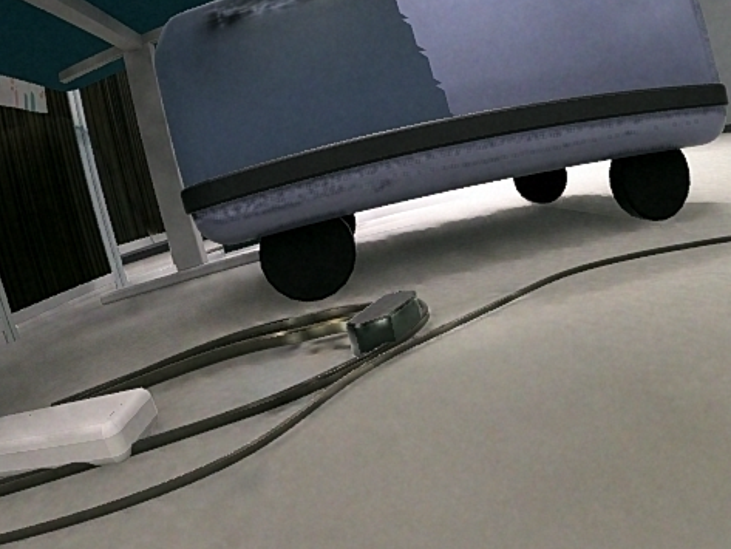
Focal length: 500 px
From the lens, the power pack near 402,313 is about 38.2 centimetres away.
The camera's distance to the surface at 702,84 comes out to 49.5 centimetres.
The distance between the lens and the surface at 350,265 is 59.6 centimetres.
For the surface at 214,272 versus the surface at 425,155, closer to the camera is the surface at 425,155.
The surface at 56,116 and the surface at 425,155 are 145.9 centimetres apart.
